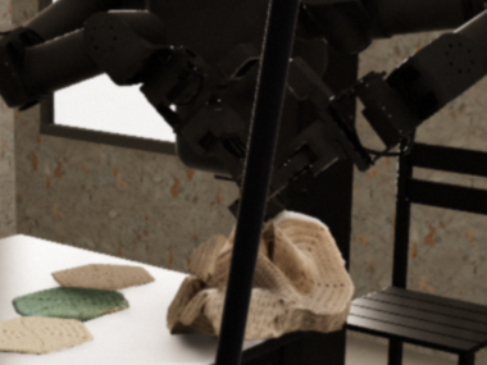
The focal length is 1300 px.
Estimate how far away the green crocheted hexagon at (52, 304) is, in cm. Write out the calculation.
Actual size ≈ 16.6 cm
Edge pixels: (12, 304), (127, 304)
Size in the image = 127 - 12 = 115 px
Depth = focal length * actual size / size in the image = 1300 * 16.6 / 115 = 187.7 cm
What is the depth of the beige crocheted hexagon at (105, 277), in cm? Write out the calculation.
Actual size ≈ 15.7 cm
Edge pixels: (52, 277), (153, 277)
Size in the image = 153 - 52 = 101 px
Depth = focal length * actual size / size in the image = 1300 * 15.7 / 101 = 202.1 cm
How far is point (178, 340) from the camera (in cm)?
178.8
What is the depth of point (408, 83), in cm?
167.2
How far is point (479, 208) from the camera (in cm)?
308.5
